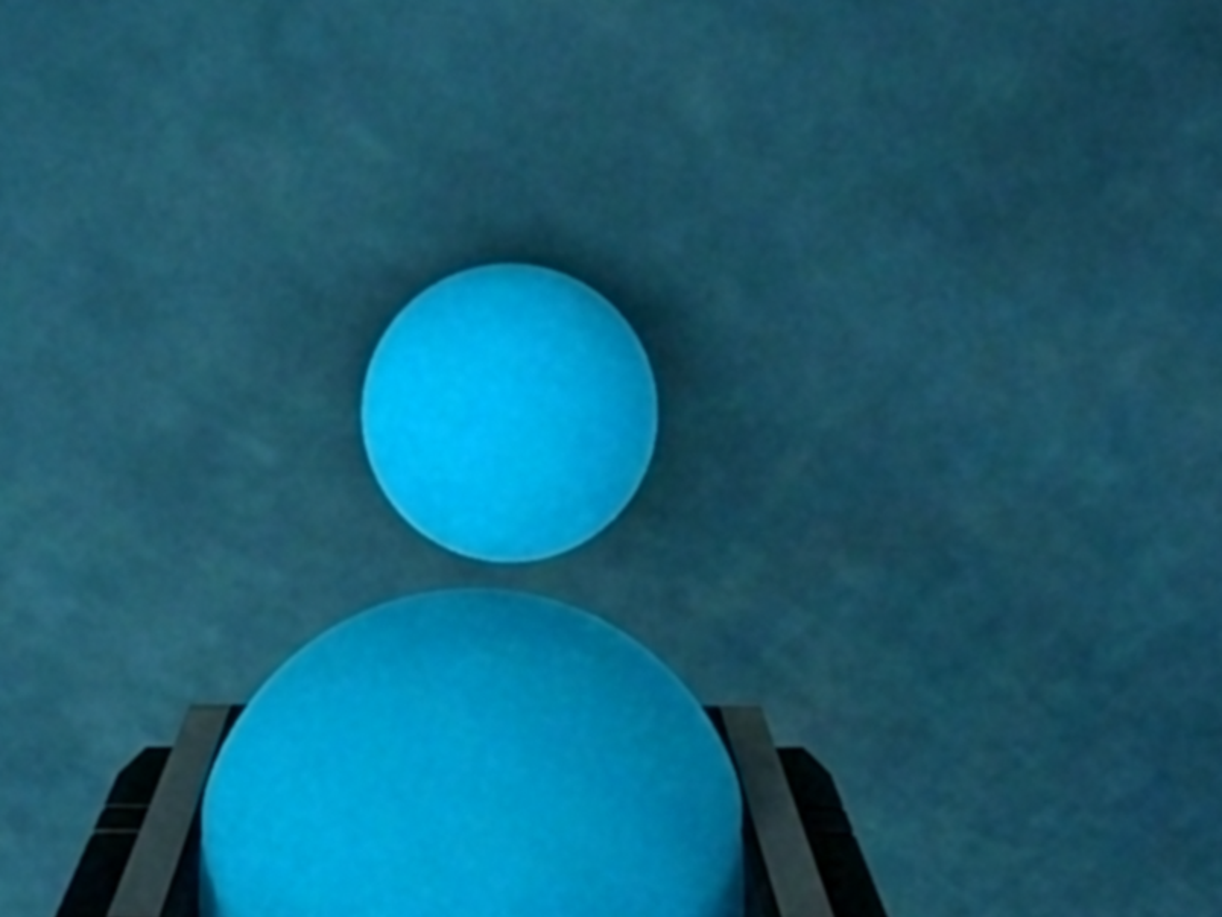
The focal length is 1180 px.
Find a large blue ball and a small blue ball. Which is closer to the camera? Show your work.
Large blue ball: at (573, 863), depth ≈ 10.7 cm
Small blue ball: at (502, 388), depth ≈ 17.8 cm
Compare the depths: 10.7 < 17.8
Closer to the camera: large blue ball
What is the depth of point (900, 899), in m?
0.299
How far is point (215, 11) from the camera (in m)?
0.193
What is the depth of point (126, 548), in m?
0.245
